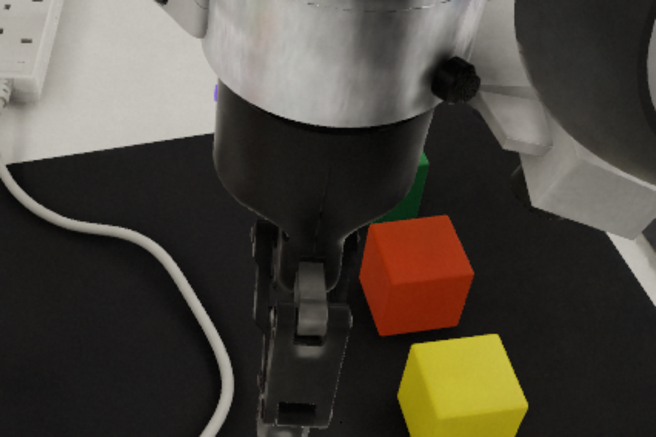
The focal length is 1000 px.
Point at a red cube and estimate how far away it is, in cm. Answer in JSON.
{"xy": [398, 280], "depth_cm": 57.2}
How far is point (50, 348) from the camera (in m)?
0.606
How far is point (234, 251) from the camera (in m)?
0.655
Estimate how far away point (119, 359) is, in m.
0.601
